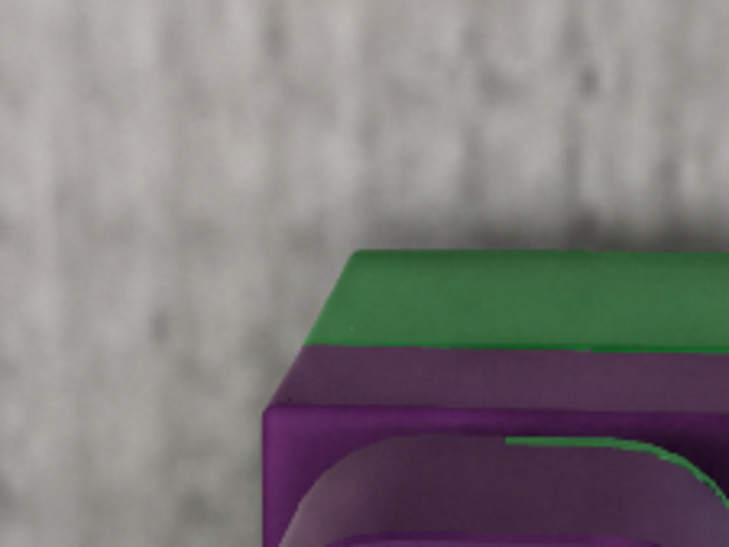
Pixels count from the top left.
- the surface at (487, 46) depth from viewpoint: 0.194m
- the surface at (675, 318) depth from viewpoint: 0.169m
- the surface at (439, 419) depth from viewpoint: 0.142m
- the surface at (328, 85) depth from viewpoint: 0.195m
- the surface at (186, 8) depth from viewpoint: 0.195m
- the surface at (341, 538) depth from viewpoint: 0.123m
